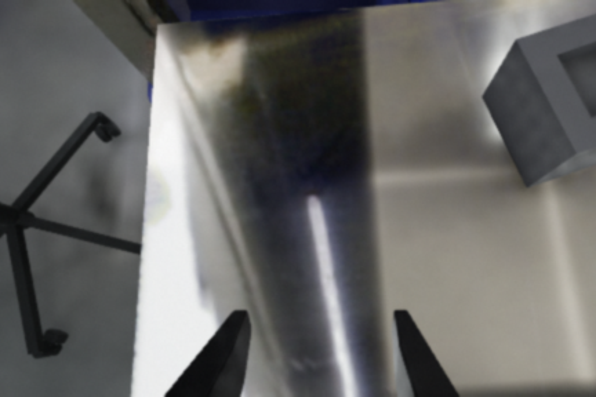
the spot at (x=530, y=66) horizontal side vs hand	Right.
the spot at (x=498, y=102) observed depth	327 mm.
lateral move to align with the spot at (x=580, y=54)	173 mm to the right.
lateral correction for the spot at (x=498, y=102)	Right.
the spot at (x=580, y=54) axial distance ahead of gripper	212 mm.
